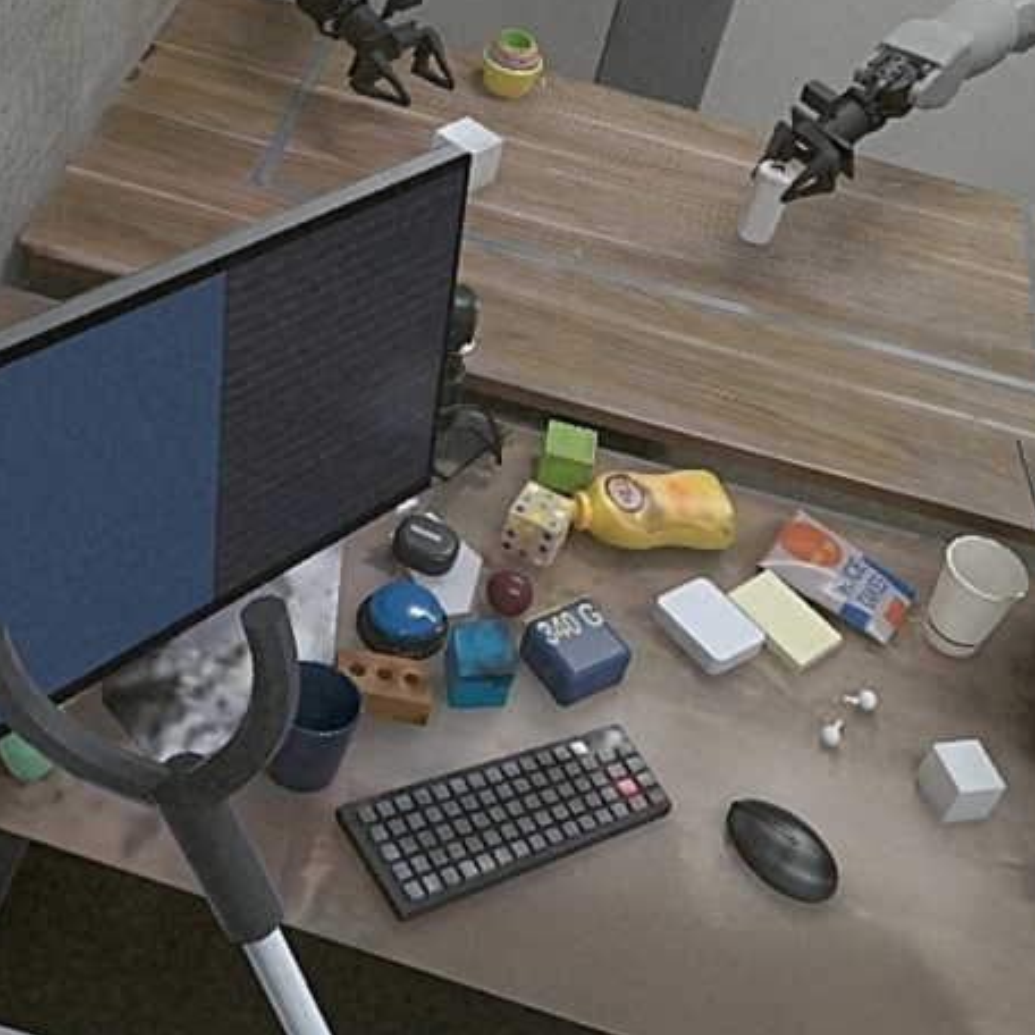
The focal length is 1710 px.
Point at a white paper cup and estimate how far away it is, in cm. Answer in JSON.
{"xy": [981, 582], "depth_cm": 182.8}
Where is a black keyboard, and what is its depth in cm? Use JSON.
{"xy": [511, 809], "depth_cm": 153.2}
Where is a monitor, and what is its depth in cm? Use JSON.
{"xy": [137, 396], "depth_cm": 131.8}
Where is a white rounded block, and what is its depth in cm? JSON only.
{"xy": [709, 632], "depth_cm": 174.2}
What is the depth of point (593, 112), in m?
2.480
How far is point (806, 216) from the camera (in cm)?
236.6
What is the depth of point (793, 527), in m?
1.900
